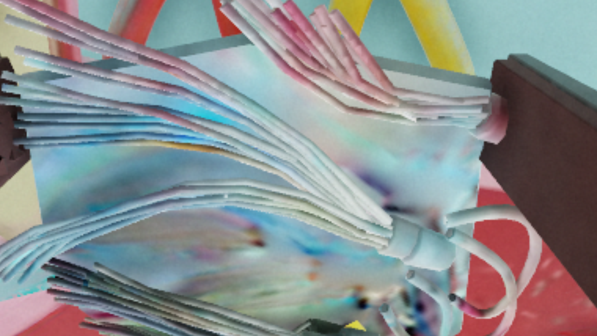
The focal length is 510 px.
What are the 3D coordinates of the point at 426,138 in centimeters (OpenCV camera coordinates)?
(2.4, -0.5, 9.4)

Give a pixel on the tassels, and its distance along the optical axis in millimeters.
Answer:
(311, 179), 96 millimeters

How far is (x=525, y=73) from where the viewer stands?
3.27 inches

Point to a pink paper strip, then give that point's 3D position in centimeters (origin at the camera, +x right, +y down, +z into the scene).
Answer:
(16, 314), at (-13.6, 7.1, 24.5)

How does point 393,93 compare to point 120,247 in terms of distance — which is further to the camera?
point 120,247

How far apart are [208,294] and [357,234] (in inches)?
2.06

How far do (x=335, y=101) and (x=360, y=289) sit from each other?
6.4 cm

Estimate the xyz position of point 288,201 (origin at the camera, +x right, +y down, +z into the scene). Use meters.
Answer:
(-0.002, 0.006, 0.093)

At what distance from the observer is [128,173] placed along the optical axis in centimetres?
10.0

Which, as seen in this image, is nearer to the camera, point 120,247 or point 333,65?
point 333,65

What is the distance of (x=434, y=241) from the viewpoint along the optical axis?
10.6 cm

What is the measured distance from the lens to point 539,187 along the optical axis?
7.5 cm

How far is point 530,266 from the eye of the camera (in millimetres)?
121

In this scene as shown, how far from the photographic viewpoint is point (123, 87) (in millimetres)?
84

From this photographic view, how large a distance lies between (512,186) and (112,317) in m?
0.114

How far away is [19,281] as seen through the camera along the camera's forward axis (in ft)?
0.389

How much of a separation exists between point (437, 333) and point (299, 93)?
0.321 ft

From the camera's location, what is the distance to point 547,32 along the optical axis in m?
0.144

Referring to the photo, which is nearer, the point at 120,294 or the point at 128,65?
the point at 128,65
